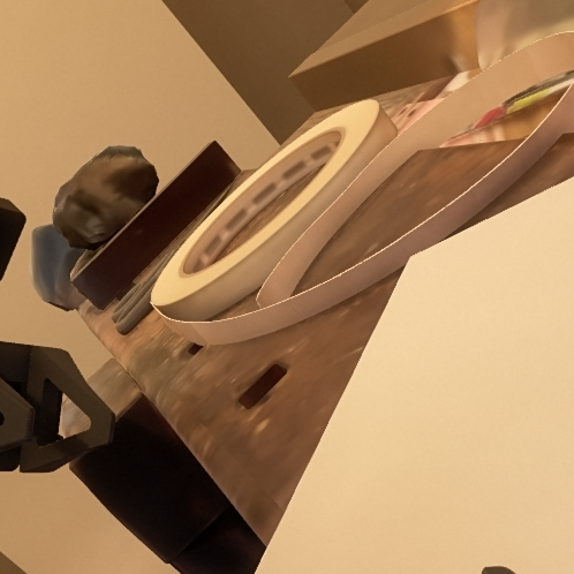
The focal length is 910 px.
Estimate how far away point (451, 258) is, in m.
0.35
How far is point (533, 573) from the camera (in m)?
0.20
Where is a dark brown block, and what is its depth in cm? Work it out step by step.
Location: (201, 174)
Edge pixels: (85, 296), (226, 154)
Size in the image = sqrt((226 - 85)^2 + (296 - 154)^2) = 200 px
Physical size: about 20.5 cm
Distance from the camera = focal length * physical size / size in the image = 910 * 20.5 / 200 = 93.3 cm
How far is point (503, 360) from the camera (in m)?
0.27
